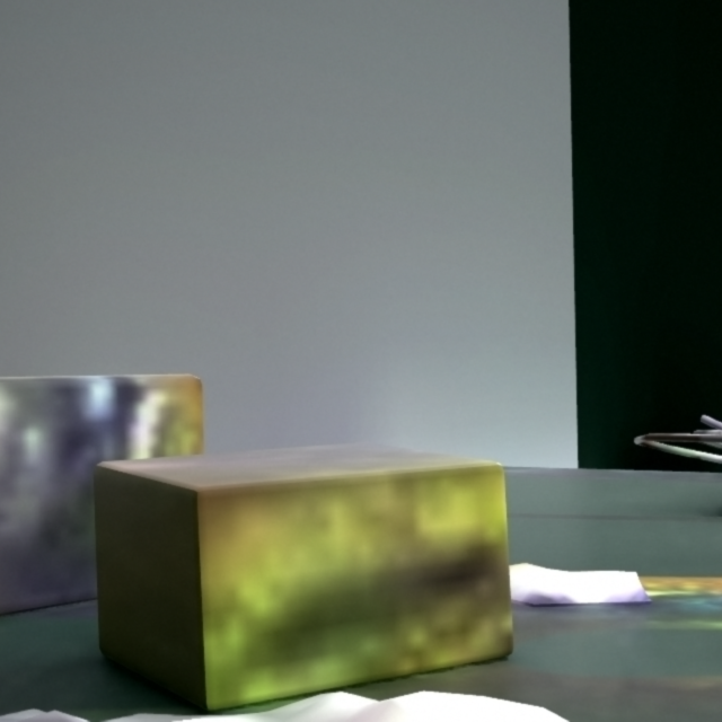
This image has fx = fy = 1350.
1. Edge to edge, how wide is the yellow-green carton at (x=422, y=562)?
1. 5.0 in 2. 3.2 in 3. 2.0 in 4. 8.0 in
1
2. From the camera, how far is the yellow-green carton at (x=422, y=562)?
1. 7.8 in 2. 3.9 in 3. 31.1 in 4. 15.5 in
4
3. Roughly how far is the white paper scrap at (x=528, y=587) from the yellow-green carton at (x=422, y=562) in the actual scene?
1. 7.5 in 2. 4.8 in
2
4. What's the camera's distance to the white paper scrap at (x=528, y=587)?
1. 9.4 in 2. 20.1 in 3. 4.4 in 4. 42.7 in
2
